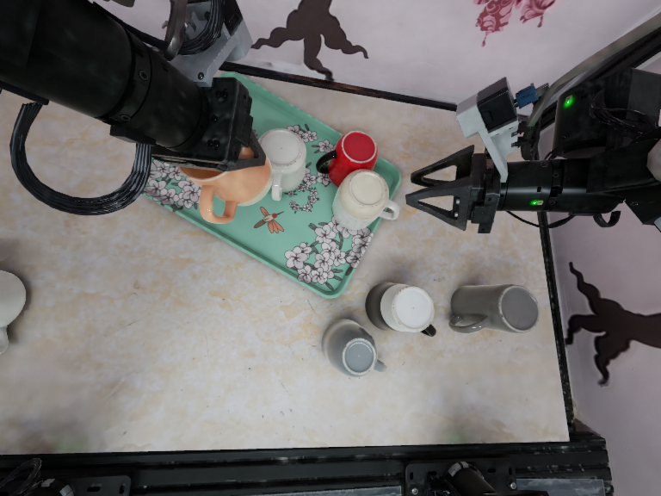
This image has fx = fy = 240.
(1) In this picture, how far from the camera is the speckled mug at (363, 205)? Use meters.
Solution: 0.394
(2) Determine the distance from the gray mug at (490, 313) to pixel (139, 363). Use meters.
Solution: 0.566
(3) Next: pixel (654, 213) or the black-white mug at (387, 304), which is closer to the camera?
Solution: pixel (654, 213)
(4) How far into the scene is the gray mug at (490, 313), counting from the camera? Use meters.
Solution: 0.392
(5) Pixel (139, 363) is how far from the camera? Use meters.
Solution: 0.390
